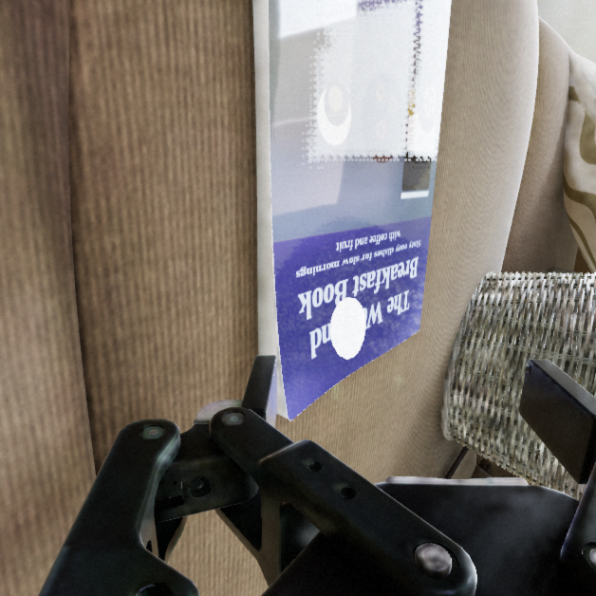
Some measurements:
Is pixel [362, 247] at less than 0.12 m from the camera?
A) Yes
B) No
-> B)
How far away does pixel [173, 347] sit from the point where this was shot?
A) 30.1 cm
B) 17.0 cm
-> B)
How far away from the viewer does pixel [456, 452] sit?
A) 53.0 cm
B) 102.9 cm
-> A)
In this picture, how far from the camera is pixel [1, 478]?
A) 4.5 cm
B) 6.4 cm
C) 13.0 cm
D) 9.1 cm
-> C)
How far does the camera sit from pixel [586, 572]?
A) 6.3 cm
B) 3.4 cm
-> A)
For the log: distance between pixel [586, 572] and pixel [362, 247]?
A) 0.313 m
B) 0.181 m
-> B)
